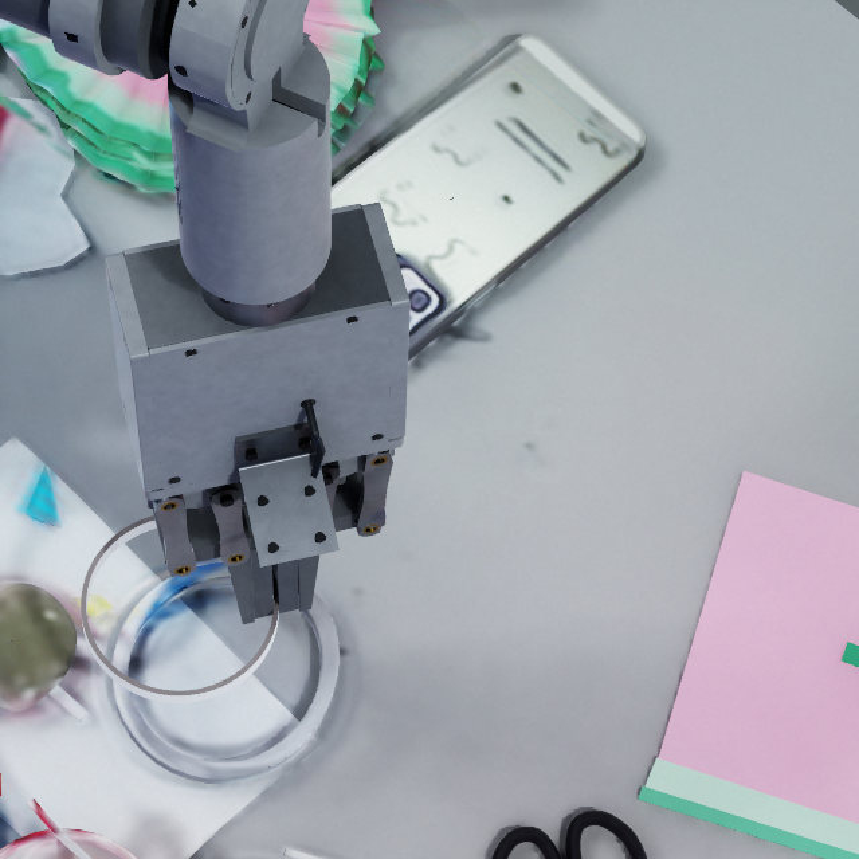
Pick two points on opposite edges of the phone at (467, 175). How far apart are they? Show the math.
Real size ≈ 7.8 cm
Opposite edges: (418, 118), (534, 254)
Size in pixels = √((534 − 418)² + (254 − 118)²) = 179 px
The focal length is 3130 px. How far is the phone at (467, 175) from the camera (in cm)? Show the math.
Depth = focal length × real size ÷ size in pixels = 3130 × 7.8 ÷ 179 = 136.4 cm
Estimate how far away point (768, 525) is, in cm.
127.7
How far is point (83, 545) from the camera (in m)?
1.24
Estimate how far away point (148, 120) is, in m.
1.28
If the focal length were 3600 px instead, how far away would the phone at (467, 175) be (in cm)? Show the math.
Depth = focal length × real size ÷ size in pixels = 3600 × 7.8 ÷ 179 = 156.9 cm
